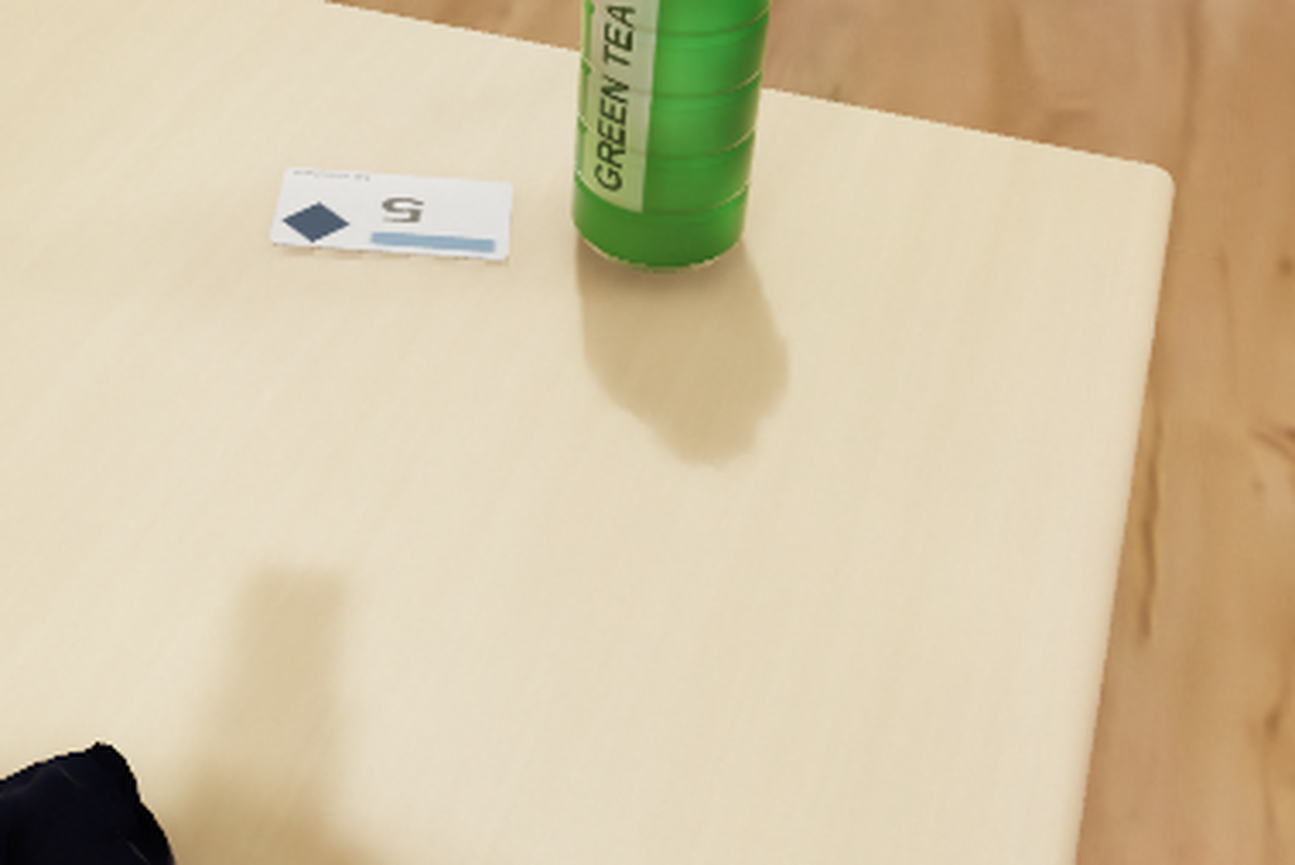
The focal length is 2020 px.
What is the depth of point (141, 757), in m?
0.53
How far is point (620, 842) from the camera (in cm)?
50.8
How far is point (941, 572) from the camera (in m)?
0.59
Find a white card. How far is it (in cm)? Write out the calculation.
Position in the image: (391, 206)
Opposite edges: (276, 205), (508, 222)
Span in pixels = sqrt((508 - 276)^2 + (222 - 205)^2) = 233 px
Real span ≈ 8.5 cm
Depth = focal length * real span / span in pixels = 2020 * 8.5 / 233 = 73.7 cm
